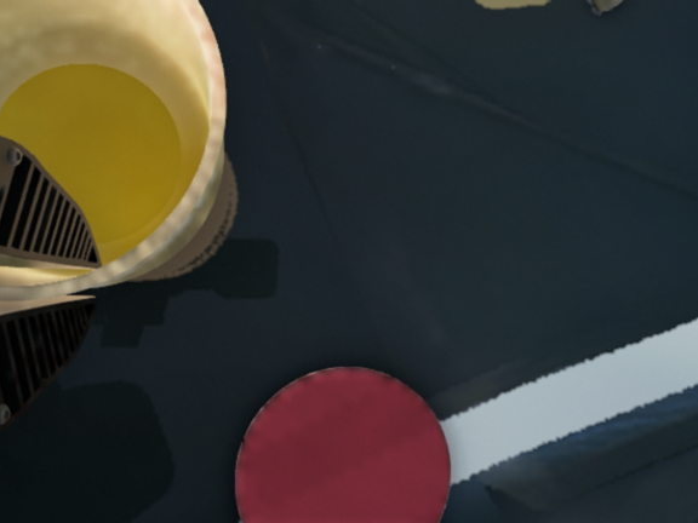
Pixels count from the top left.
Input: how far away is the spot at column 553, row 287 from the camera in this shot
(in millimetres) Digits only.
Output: 289
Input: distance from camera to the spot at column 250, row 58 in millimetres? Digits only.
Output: 270
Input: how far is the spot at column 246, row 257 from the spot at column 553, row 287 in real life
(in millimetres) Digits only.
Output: 131
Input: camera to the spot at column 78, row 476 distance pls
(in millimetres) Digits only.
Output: 258
